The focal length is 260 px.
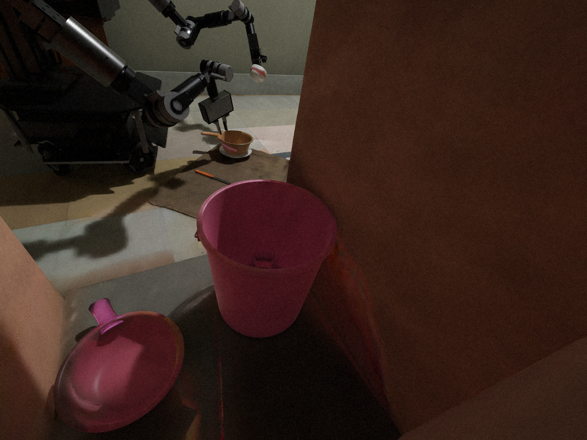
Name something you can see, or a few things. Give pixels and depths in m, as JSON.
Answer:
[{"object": "orange-brown scoop", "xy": [234, 144], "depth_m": 1.302}, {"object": "pink plastic bucket", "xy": [254, 273], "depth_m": 0.470}]

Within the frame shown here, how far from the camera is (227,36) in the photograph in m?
1.915

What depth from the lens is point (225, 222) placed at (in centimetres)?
69.1

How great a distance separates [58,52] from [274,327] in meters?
1.308

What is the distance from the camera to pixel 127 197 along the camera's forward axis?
3.479 ft

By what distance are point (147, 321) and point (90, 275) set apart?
0.300 m

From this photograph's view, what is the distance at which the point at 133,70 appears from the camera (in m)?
0.716

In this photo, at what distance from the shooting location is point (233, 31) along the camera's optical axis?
191.3 cm

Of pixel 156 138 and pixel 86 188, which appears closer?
pixel 86 188

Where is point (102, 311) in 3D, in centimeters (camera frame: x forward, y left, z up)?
(62.2, 45.0, -21.6)

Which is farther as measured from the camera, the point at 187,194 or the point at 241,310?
the point at 187,194

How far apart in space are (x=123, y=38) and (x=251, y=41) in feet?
3.288

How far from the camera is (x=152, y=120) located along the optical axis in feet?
2.601

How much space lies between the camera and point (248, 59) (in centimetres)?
207.8

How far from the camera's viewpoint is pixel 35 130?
1.037 meters

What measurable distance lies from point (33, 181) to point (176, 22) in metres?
1.019

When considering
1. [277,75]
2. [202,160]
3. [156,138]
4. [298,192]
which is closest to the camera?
[298,192]

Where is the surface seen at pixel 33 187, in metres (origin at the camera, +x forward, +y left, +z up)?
(1.027, 1.012, 0.126)
